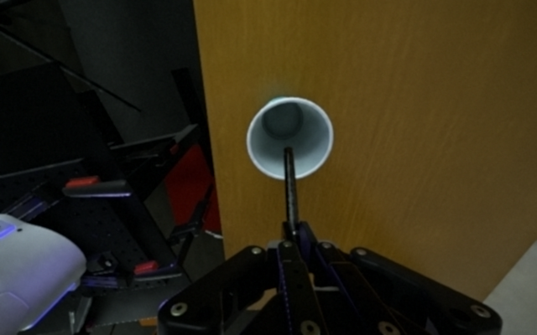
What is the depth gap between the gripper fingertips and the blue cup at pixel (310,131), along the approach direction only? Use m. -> approximately 0.137m
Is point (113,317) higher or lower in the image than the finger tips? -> lower
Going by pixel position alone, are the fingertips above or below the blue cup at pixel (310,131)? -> below
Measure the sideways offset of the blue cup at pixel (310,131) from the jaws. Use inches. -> right 1.8in
